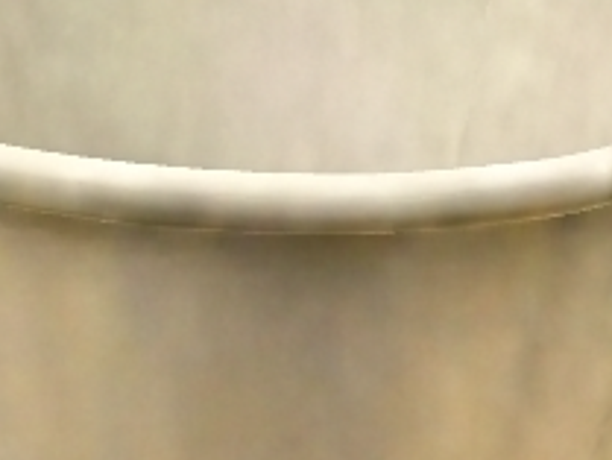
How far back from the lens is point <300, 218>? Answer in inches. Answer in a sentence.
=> Point <300, 218> lies at roughly 2.9 inches from the camera.
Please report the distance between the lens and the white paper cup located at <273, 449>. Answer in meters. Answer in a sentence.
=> The white paper cup located at <273, 449> is at a depth of 0.085 meters.
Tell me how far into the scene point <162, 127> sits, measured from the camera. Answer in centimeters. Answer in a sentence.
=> Measured from the camera, point <162, 127> is 16.2 centimeters away.
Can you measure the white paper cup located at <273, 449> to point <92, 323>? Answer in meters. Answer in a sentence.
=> The 3D distance between the white paper cup located at <273, 449> and point <92, 323> comes to 0.012 meters.
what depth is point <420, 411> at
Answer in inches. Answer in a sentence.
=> The z-distance from the camera to point <420, 411> is 3.3 inches.
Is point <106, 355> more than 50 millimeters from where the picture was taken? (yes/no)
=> Yes.
